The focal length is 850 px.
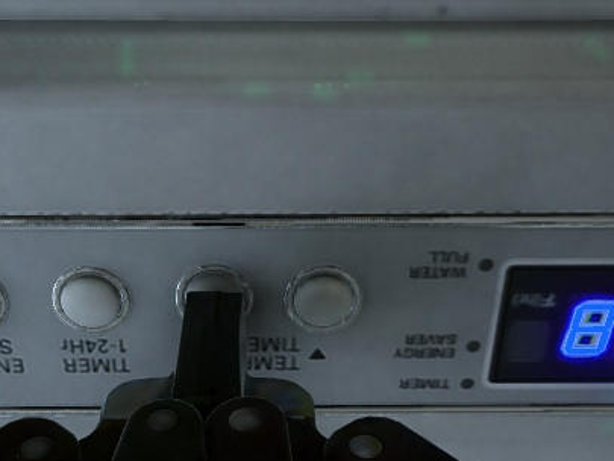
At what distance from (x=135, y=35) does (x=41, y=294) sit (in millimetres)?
56

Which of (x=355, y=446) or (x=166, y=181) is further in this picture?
(x=166, y=181)

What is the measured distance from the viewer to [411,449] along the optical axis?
0.405 ft

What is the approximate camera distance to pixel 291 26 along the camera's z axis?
6.59 inches

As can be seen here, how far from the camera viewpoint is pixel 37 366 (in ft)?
0.591

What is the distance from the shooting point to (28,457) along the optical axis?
0.119 meters

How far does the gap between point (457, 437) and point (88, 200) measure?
3.88 inches

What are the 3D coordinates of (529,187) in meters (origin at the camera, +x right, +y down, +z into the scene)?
(0.043, -0.008, 0.168)

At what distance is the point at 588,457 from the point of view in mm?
201

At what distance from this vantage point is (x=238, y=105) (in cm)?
15.7

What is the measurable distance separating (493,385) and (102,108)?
0.102 m

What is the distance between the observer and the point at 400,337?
0.597 feet

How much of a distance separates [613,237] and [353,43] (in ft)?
0.211

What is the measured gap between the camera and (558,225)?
0.172m

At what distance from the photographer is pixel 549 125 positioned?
6.40 inches

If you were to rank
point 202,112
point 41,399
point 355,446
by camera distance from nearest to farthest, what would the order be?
1. point 355,446
2. point 202,112
3. point 41,399

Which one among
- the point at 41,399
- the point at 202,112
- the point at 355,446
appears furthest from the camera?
the point at 41,399

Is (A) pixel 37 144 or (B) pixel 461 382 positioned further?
(B) pixel 461 382

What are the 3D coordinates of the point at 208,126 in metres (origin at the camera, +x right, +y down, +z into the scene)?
(-0.018, -0.019, 0.158)

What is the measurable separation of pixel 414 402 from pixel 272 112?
0.074m

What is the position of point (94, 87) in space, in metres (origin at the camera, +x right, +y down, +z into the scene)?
(-0.039, -0.026, 0.156)

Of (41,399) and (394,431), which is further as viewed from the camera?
(41,399)

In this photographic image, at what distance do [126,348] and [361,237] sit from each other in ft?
0.181
